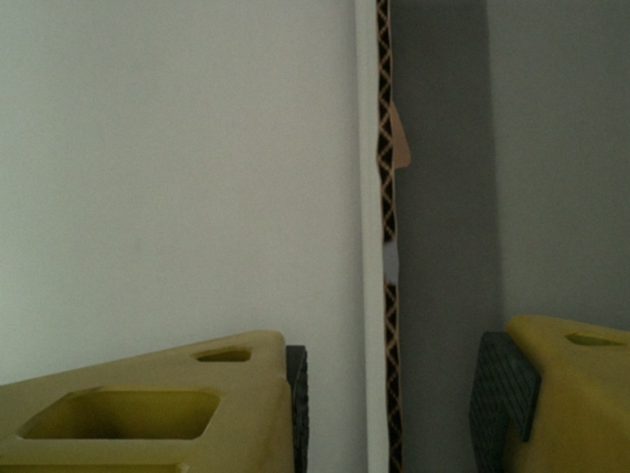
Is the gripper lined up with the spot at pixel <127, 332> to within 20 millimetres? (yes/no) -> no
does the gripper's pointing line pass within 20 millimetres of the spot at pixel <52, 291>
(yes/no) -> no
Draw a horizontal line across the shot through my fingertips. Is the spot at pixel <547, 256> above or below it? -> above
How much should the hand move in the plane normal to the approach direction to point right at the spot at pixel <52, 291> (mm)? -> 50 millimetres left, 12 millimetres down
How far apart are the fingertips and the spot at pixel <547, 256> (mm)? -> about 46 millimetres
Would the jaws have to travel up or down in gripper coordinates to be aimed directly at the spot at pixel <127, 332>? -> down
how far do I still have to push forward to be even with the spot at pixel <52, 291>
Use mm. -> about 35 millimetres
